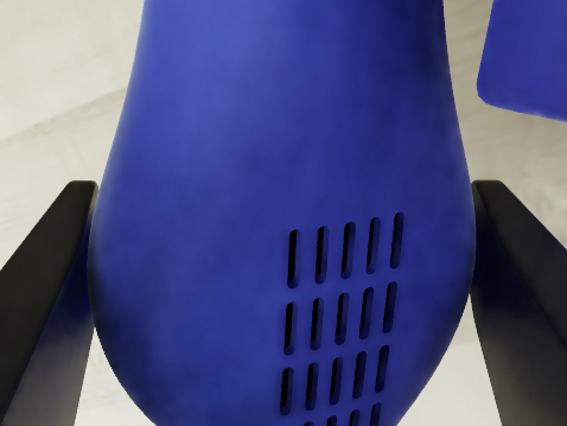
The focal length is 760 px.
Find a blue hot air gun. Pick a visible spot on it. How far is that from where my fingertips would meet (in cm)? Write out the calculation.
Where the fingertips would meet: at (269, 202), depth ≈ 11.8 cm
Blue hot air gun: at (236, 291), depth ≈ 8.9 cm
Ahead = object depth - fingertip depth = 8.9 - 11.8 = -2.9 cm
Right of the fingertips ≈ -0.5 cm
Down from the fingertips ≈ 0.7 cm
Total distance = sqrt(ahead^2 + right^2 + down^2) = sqrt((-2.9)^2 + (-0.5)^2 + 0.7^2) = 3.0 cm
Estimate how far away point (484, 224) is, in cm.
10.8
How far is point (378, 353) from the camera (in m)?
0.099
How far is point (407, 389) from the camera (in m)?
0.106
